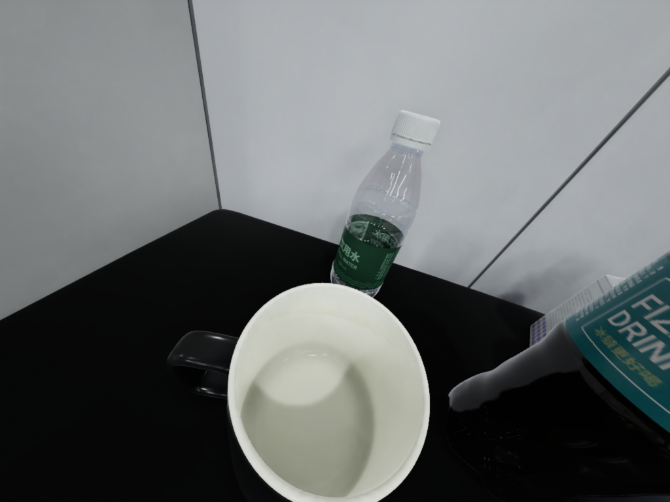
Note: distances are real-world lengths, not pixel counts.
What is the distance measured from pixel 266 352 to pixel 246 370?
0.082 feet

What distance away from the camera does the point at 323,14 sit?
0.175 m

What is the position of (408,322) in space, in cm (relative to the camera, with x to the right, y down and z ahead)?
(8.2, 7.9, 22.0)

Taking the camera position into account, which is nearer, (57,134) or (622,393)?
(622,393)

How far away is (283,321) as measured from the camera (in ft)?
0.407

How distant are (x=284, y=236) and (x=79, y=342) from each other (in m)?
0.206

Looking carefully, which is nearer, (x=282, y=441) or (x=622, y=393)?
(x=622, y=393)

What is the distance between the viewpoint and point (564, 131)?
0.585 ft

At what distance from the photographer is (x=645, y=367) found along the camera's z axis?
6.6 centimetres

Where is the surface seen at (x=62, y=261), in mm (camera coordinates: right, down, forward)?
(-236, 9, 172)

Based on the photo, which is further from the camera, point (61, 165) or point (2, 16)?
point (61, 165)

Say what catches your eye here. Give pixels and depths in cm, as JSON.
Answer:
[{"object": "clear water bottle", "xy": [394, 207], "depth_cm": 15.3}, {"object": "black mug", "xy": [327, 404], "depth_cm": 14.1}]

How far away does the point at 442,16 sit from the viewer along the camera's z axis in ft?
0.521

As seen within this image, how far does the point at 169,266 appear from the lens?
0.690 feet

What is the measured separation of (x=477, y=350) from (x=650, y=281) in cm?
17.3

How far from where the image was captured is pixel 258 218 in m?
0.319

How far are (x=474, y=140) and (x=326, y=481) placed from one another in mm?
293

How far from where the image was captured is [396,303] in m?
0.238
